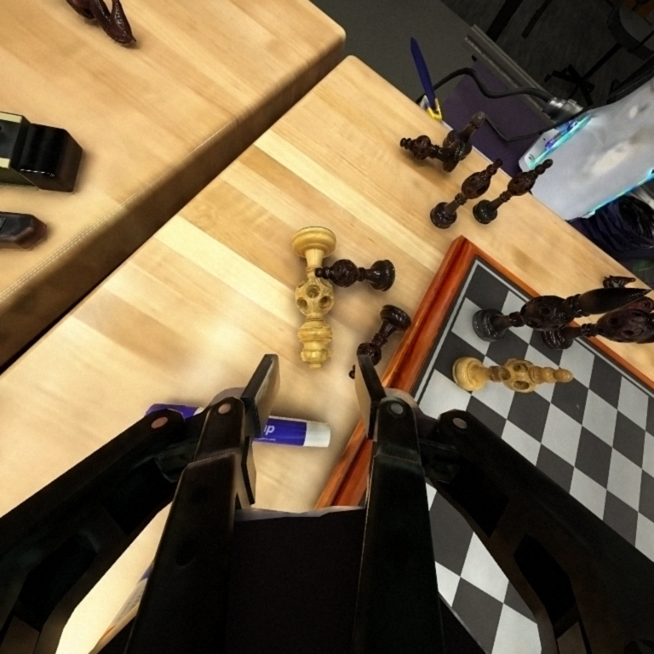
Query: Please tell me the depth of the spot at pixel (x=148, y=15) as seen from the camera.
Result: 0.206m.
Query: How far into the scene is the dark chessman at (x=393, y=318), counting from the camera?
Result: 0.169m.
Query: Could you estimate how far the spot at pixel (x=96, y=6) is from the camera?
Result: 0.178m.
